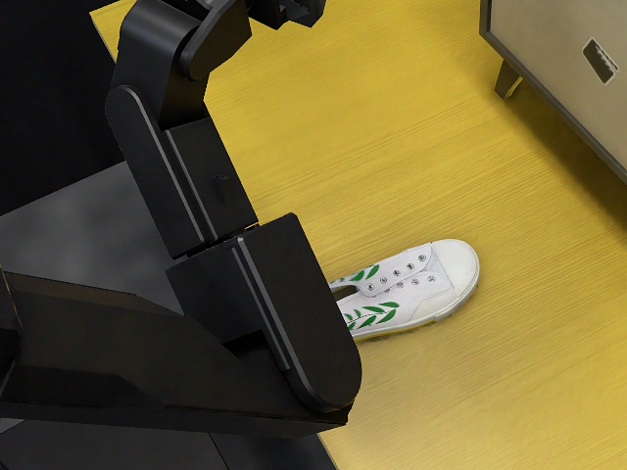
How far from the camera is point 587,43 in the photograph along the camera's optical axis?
3.893 ft

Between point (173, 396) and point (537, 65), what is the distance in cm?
69.6

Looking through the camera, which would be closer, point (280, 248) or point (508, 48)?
point (280, 248)

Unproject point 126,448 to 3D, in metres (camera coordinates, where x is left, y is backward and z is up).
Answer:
(0.302, -1.801, -0.347)

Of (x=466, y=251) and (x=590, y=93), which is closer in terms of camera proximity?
(x=590, y=93)

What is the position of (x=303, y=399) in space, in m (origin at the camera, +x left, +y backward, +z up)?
(0.008, -0.900, -0.133)

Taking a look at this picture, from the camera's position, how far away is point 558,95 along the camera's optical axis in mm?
1302

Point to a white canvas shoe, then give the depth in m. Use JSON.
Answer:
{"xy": [407, 294], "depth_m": 1.306}

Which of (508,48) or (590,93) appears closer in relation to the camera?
(590,93)

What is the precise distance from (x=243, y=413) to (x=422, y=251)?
522 mm

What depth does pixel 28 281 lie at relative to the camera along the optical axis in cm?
77.0

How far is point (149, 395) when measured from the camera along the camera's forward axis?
0.80m

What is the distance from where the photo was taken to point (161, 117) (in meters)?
0.92

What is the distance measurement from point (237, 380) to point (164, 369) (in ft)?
0.24

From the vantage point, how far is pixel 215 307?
3.017ft

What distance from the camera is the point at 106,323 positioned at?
79.0cm

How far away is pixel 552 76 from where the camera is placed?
1294 millimetres

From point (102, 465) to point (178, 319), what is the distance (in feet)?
3.37
